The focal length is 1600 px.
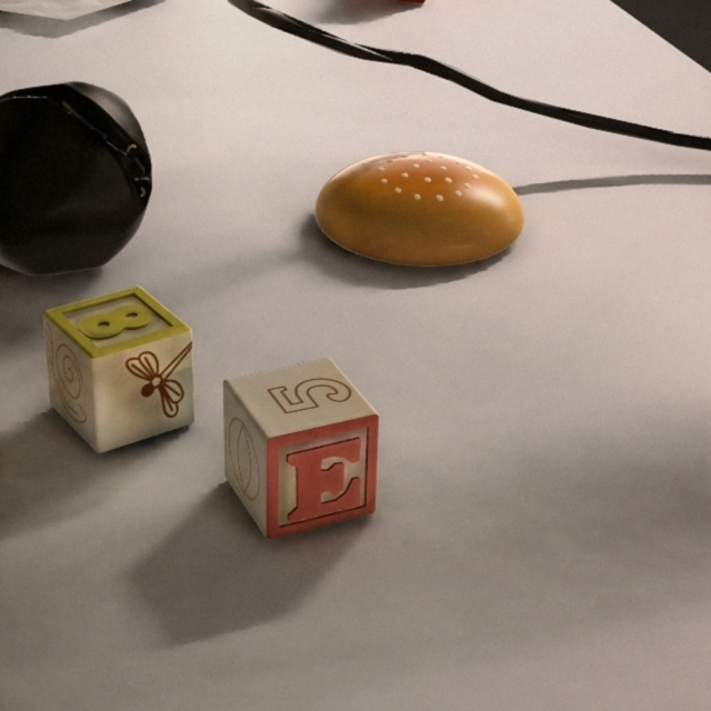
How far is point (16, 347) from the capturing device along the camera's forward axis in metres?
0.476

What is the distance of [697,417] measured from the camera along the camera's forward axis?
0.453 metres

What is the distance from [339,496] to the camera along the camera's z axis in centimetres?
40.0

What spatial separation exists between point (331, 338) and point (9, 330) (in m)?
0.097

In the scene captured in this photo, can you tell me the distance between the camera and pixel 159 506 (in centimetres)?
40.8

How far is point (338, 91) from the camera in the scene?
2.187 ft

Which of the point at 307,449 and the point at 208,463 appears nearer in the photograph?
the point at 307,449

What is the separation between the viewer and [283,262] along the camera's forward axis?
529 millimetres

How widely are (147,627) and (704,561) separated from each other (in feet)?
0.450

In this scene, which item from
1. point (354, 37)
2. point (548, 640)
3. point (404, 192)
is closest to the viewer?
point (548, 640)

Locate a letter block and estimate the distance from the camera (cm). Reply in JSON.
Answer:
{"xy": [111, 348], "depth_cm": 41.5}

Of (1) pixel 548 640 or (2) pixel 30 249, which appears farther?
(2) pixel 30 249

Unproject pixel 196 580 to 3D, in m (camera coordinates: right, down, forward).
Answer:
(-0.038, 0.054, 0.383)

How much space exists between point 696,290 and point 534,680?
0.202 metres

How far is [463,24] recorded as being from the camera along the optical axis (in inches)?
29.38

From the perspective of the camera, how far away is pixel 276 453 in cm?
38.4

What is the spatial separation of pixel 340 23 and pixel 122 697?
459 mm

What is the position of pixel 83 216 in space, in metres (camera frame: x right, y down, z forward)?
(-0.083, -0.043, 0.489)
